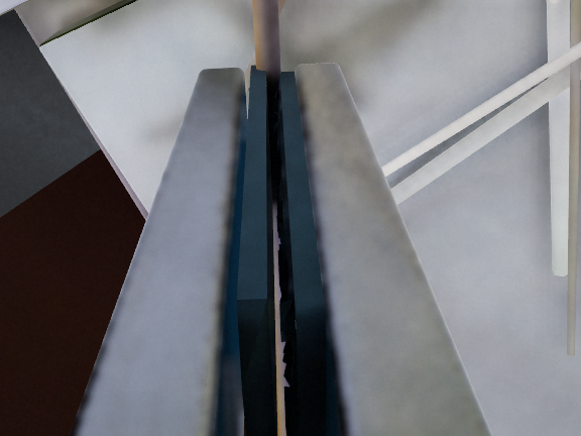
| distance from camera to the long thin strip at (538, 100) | 11 cm. |
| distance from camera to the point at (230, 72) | 9 cm. |
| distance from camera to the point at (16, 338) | 119 cm. |
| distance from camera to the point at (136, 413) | 4 cm. |
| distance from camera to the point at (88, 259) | 108 cm. |
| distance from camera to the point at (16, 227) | 106 cm. |
